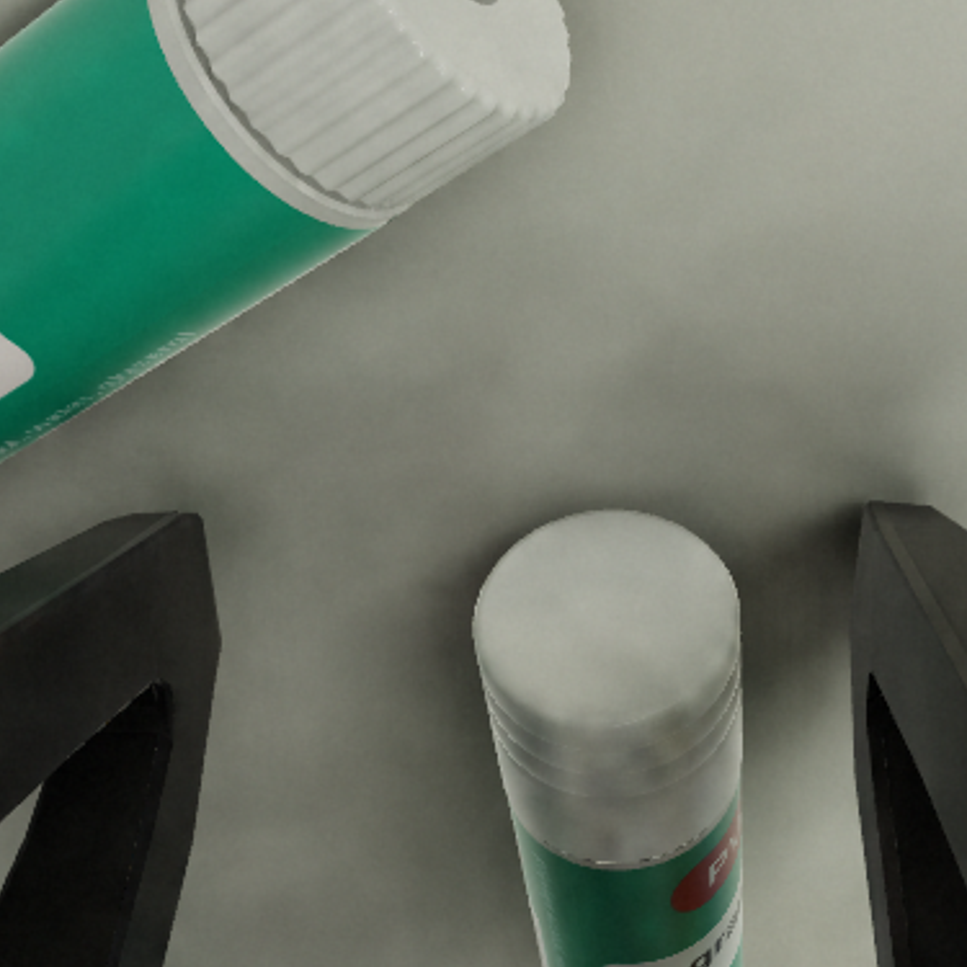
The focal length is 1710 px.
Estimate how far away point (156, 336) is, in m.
0.094
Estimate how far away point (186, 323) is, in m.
0.094
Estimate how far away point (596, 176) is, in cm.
11.0
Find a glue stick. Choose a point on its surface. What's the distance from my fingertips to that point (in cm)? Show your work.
Where the fingertips would meet: at (531, 571), depth ≈ 13.5 cm
Glue stick: at (117, 230), depth ≈ 8.7 cm
Ahead = object depth − fingertip depth = 8.7 − 13.5 = -4.8 cm
Right of the fingertips ≈ -1.7 cm
Down from the fingertips ≈ -2.3 cm
Distance = √(ahead² + right² + down²) = √((-4.8)² + (-1.7)² + (-2.3)²) = 5.6 cm
